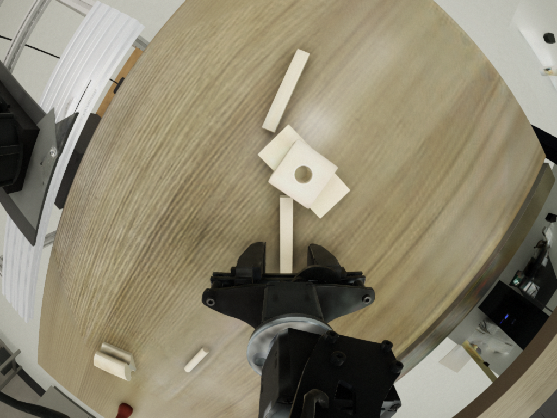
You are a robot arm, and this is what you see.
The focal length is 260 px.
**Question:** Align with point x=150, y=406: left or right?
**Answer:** left

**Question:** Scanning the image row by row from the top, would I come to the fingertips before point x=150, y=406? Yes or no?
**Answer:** Yes.

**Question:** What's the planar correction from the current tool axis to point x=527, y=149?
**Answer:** Go 279 millimetres to the right and 105 millimetres up.

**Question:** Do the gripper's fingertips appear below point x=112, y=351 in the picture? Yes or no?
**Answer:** No.

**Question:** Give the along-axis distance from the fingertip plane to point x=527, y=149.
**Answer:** Around 11 millimetres to go.

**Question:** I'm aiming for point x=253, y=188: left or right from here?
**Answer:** Left for point x=253, y=188.

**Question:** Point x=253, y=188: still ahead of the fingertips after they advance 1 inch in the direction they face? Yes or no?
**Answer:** No

